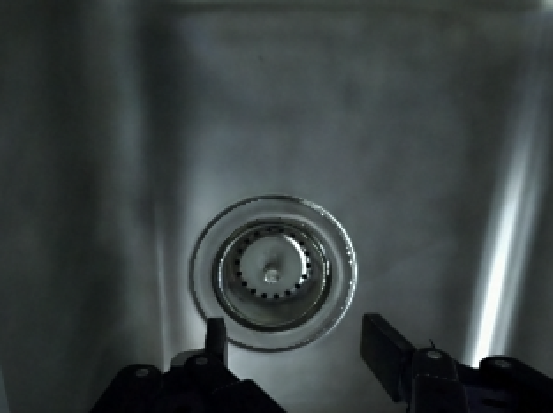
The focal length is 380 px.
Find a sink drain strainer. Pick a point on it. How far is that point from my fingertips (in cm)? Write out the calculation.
Where the fingertips would meet: at (290, 329), depth ≈ 17.5 cm
Sink drain strainer: at (280, 290), depth ≈ 29.9 cm
Ahead = object depth − fingertip depth = 29.9 − 17.5 = 12.4 cm
Right of the fingertips ≈ 1.1 cm
Down from the fingertips ≈ -0.9 cm
Total distance = √(ahead² + right² + down²) = √(12.4² + 1.1² + (-0.9)²) = 12.5 cm
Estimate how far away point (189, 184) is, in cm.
25.0
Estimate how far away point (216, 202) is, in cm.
25.3
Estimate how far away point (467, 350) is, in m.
0.277
